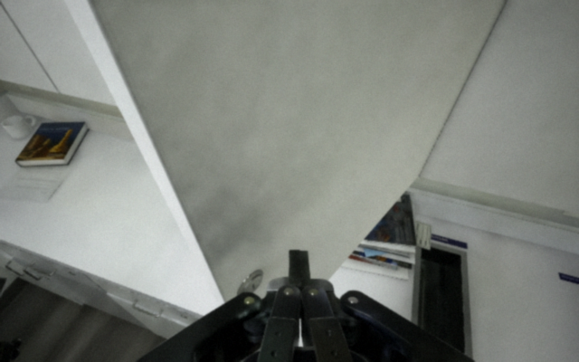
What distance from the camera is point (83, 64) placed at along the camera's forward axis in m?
0.667

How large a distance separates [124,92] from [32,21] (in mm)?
789

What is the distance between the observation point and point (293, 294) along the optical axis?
5.62 inches

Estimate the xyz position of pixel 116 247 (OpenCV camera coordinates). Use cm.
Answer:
(-58.6, 22.5, 101.3)

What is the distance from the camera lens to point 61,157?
1.231 meters

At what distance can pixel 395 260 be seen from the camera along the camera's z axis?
945 millimetres

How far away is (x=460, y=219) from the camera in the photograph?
1066 mm

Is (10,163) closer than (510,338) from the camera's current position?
No

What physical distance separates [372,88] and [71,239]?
1191mm

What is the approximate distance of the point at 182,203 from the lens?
0.388 feet

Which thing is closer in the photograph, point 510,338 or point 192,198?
point 192,198

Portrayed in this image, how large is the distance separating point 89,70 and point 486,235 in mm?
1281

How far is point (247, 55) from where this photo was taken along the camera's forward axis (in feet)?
0.340

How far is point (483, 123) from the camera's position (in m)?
0.470

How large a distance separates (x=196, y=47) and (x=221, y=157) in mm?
45

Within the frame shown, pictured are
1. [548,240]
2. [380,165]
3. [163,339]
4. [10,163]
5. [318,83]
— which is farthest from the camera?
[163,339]

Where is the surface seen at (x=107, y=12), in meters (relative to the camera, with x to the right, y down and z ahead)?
(-0.041, -0.038, 0.067)
